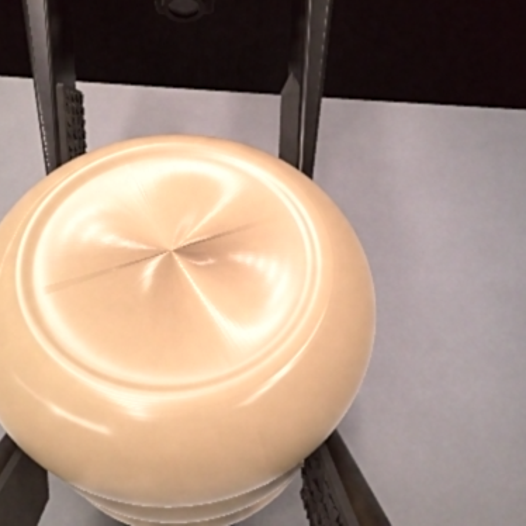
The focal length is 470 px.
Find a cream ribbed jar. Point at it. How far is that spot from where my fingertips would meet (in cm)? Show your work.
Where the fingertips would meet: at (175, 457), depth ~ 12.7 cm
Cream ribbed jar: at (145, 256), depth ~ 11.2 cm
Ahead = object depth - fingertip depth = 11.2 - 12.7 = -1.5 cm
Right of the fingertips ~ -0.6 cm
Down from the fingertips ~ -5.4 cm
Total distance = sqrt(ahead**2 + right**2 + down**2) = sqrt((-1.5)**2 + (-0.6)**2 + (-5.4)**2) = 5.6 cm
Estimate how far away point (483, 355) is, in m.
0.21
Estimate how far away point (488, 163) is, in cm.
27.9
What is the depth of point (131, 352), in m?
0.10
